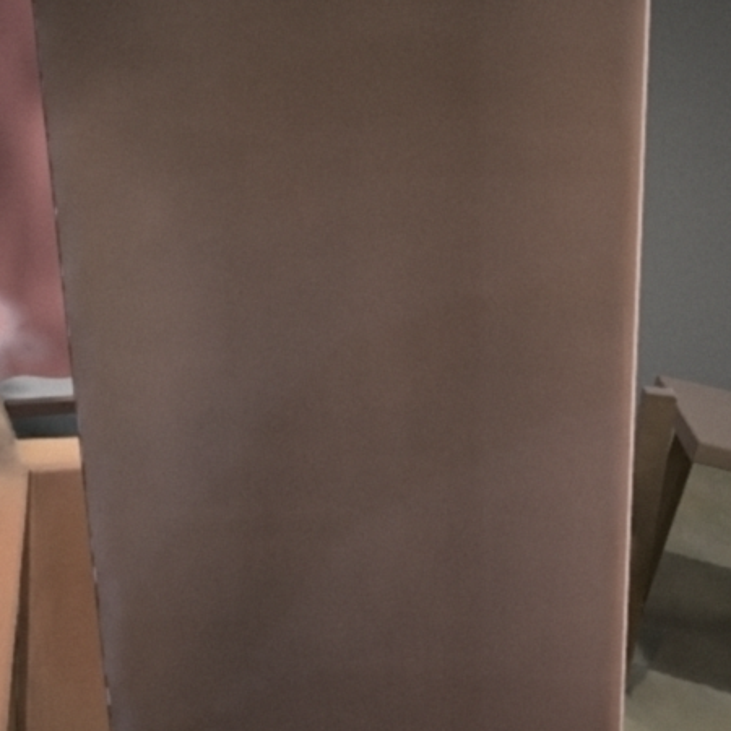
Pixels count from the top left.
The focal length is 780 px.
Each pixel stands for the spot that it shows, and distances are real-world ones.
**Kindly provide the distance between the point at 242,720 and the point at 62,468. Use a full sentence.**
Taking depth into account, the point at 242,720 and the point at 62,468 are 776 millimetres apart.

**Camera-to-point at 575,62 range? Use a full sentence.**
The depth of the point at 575,62 is 38 millimetres.

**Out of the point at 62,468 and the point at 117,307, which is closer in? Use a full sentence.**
Of the point at 62,468 and the point at 117,307, the lower depth value goes to the point at 117,307.

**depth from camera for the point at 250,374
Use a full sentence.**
Along the camera's viewing axis, the point at 250,374 is 41 millimetres out.

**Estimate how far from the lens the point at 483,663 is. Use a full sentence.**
The distance from the camera to the point at 483,663 is 43 millimetres.

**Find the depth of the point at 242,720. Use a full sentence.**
Judging by eye, the point at 242,720 is 44 millimetres from the camera.

